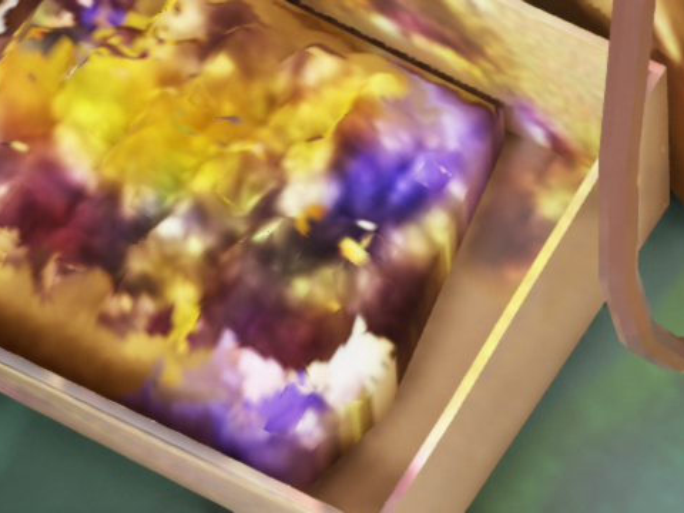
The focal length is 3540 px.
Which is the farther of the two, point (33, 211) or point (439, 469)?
point (33, 211)

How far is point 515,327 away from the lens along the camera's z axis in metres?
0.834

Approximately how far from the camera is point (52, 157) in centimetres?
88.4

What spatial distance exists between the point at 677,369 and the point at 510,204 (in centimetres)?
18.1

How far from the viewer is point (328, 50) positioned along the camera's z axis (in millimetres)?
901

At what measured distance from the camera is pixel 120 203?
34.48 inches

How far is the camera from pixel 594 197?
0.848 meters

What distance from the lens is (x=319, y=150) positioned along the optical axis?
0.880 meters

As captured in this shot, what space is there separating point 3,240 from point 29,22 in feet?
0.199

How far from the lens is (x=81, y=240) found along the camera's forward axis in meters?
0.876

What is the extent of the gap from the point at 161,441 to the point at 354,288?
0.074 m

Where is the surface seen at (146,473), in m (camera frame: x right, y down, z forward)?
(-0.049, 0.055, 0.891)

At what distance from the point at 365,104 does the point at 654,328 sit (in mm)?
185

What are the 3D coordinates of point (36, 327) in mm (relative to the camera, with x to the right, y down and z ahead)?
(-76, 17, 878)

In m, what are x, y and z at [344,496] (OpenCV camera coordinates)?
(0.001, 0.060, 0.881)

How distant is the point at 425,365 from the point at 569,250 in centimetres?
6.5

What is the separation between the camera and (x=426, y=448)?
0.813m

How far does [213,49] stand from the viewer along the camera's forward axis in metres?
0.896

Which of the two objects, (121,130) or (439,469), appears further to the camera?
(121,130)

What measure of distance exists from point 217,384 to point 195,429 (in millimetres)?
14

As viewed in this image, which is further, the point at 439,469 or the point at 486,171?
the point at 486,171
